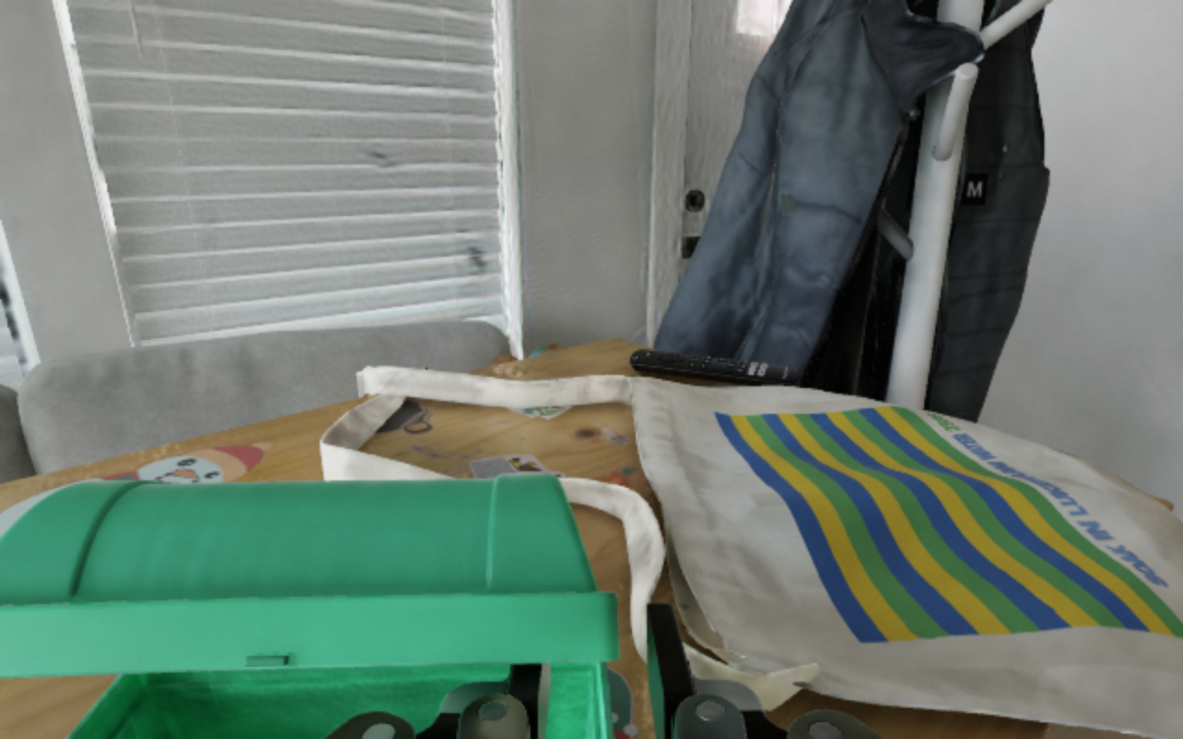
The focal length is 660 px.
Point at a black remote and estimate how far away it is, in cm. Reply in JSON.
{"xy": [690, 363], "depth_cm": 61.6}
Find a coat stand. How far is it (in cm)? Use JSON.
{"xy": [919, 266], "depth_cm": 69.4}
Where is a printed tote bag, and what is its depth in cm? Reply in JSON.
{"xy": [991, 603], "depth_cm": 30.1}
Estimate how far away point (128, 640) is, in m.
0.13
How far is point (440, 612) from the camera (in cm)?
13.0
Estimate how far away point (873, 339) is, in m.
0.77
